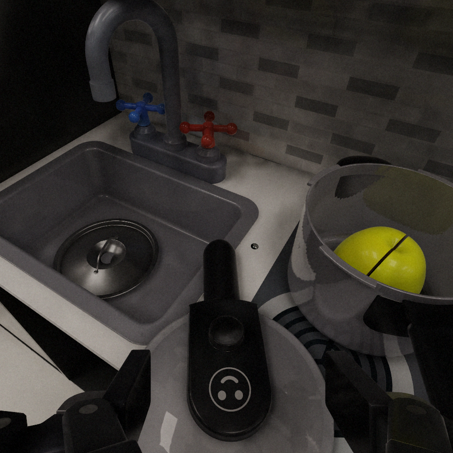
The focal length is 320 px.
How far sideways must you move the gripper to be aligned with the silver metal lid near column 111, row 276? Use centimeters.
Something like 12.1 centimeters to the left.
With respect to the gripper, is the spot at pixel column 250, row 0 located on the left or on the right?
Should be right.
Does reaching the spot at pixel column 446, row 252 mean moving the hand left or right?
That's right.
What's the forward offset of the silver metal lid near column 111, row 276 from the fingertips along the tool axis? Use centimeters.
22.6 centimeters along the approach axis.
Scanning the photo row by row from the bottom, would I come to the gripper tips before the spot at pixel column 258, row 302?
Yes.
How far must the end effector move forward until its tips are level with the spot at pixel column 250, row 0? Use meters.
0.169 meters forward.
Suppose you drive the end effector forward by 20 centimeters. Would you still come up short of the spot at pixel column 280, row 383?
No
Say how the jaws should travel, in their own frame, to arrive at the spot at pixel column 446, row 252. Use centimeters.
It's 16.8 centimeters to the right, 3.8 centimeters up and 11.5 centimeters forward in the gripper's frame.
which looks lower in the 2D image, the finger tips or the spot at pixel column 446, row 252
The finger tips are lower in the 2D image.
